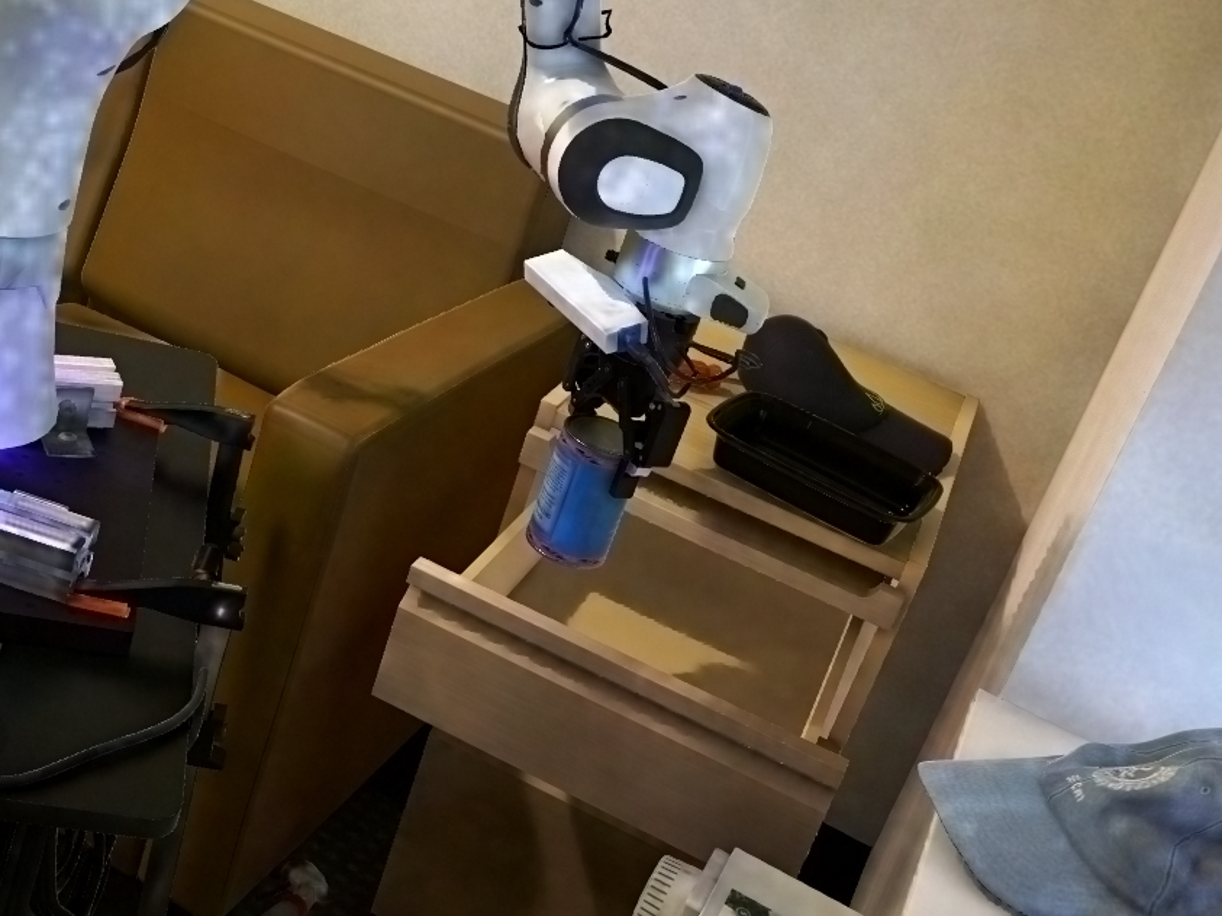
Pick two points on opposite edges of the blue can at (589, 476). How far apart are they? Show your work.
Actual size ≈ 13.4 cm
Edges: (559, 564), (610, 419)
Size in the image = √((610 - 559)² + (564 - 419)²) = 154 px
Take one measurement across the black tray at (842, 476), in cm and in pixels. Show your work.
Actual size ≈ 22.3 cm
Edges: (708, 413), (919, 518)
Size in the image = √((919 - 708)² + (518 - 413)²) = 236 px
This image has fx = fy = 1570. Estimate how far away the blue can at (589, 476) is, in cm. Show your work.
Depth = focal length · actual size / size in the image = 1570 · 13.4 / 154 = 136.6 cm
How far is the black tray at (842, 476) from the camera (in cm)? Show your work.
Depth = focal length · actual size / size in the image = 1570 · 22.3 / 236 = 148.4 cm
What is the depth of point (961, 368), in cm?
192.5
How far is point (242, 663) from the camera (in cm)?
153.0
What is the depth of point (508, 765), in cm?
164.7
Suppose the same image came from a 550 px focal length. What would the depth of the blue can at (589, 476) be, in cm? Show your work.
Depth = focal length · actual size / size in the image = 550 · 13.4 / 154 = 47.9 cm
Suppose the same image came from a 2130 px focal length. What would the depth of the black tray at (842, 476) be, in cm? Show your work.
Depth = focal length · actual size / size in the image = 2130 · 22.3 / 236 = 201.3 cm
